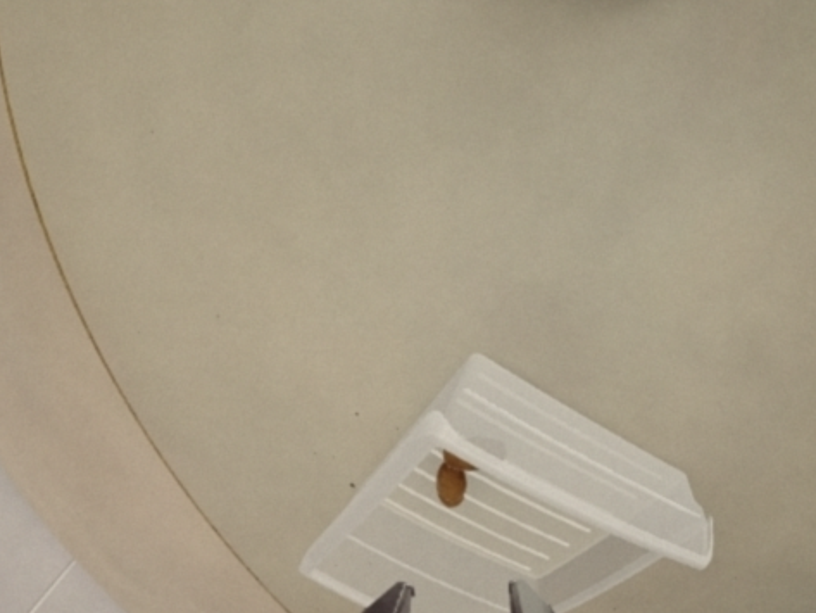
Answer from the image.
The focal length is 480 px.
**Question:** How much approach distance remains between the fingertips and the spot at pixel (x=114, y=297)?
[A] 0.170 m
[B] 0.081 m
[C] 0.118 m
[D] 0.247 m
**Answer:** [B]

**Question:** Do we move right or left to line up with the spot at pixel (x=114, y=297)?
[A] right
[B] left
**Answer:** [B]

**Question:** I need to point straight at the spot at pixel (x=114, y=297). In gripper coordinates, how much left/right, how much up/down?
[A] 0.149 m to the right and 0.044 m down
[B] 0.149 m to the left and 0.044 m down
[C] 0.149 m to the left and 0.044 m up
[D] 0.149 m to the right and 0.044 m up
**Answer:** [C]

